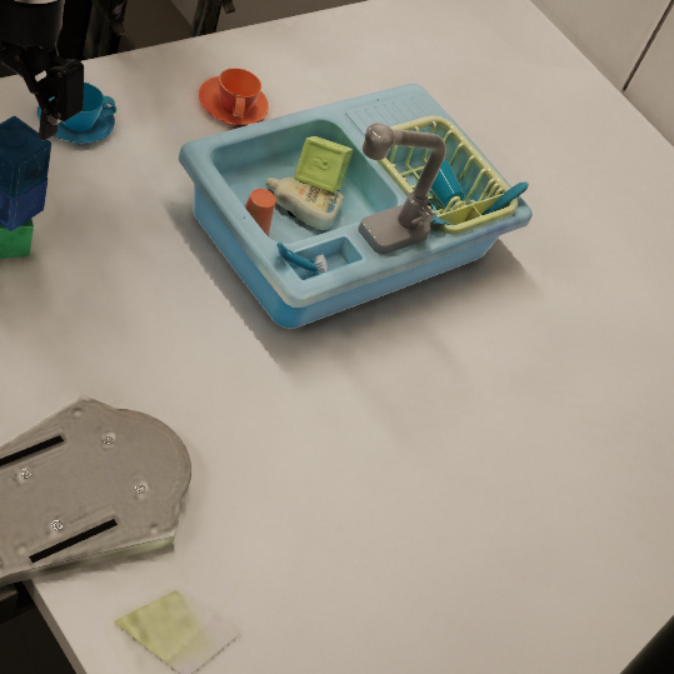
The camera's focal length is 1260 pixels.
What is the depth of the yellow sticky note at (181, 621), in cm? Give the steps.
True size ~ 6.7 cm
Opposite edges: (156, 654), (196, 603)
Apparent size = sqrt((196 - 156)**2 + (654 - 603)**2) = 65 px
Depth = focal length * true size / apparent size = 1260 * 6.7 / 65 = 129.9 cm
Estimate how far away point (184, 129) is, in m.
1.680
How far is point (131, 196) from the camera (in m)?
1.578
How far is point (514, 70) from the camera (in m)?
1.976
